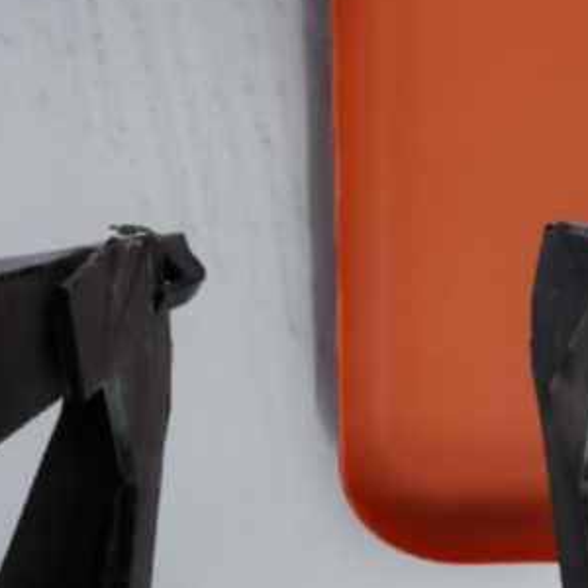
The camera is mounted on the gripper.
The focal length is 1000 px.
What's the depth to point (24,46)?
roughly 156 mm
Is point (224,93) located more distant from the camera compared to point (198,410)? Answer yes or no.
no
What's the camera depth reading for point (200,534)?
roughly 204 mm
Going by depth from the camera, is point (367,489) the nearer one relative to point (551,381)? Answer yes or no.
no
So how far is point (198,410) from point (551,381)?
roughly 107 mm
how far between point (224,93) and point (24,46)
roughly 32 mm
